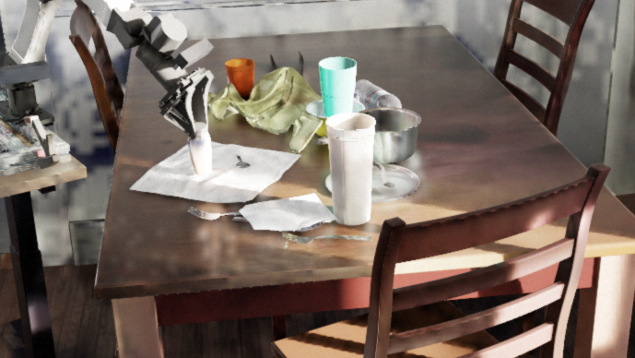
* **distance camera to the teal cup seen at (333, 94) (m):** 2.23
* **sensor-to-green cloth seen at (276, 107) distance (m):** 2.37
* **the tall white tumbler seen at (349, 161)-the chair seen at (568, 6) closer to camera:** tall white tumbler
